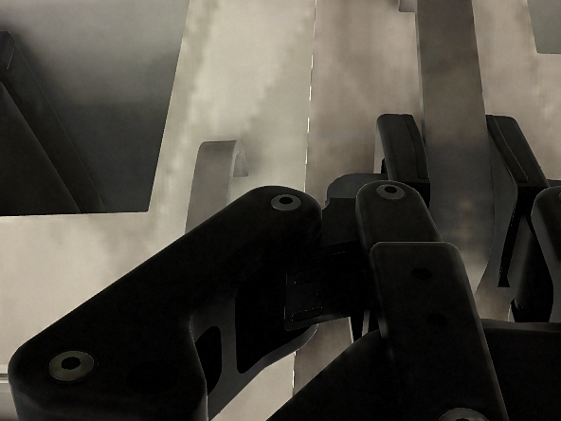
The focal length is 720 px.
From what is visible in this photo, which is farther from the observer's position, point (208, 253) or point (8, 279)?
point (8, 279)

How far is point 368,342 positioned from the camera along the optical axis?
95mm

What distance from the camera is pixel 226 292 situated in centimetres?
10.6

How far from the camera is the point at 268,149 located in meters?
0.289

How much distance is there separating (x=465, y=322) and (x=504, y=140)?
0.237 feet

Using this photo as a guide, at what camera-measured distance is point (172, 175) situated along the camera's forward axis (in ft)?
0.943

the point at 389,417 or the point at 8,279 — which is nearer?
the point at 389,417

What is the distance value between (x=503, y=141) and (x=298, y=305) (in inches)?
2.33

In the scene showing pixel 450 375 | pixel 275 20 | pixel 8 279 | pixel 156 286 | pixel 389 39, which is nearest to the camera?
pixel 450 375

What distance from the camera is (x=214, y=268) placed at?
0.105m

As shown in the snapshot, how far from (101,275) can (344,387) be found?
0.193 m

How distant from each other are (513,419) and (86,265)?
0.691 ft

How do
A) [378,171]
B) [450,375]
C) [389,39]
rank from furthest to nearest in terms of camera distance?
[389,39] → [378,171] → [450,375]

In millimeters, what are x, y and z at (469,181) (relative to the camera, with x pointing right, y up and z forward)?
(38, 6, 146)

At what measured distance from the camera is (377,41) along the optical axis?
206 millimetres

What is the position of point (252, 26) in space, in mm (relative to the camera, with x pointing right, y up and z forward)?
(-13, 85, 332)

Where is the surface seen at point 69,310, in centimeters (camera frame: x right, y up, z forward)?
(-7.6, -3.6, 25.9)

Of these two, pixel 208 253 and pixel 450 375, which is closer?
pixel 450 375

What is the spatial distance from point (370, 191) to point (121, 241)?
0.167 meters

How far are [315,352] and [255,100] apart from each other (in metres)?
0.172

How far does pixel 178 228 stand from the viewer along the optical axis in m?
0.273

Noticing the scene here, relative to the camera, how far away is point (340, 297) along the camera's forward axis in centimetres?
12.6

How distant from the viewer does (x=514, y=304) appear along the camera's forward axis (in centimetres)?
13.7
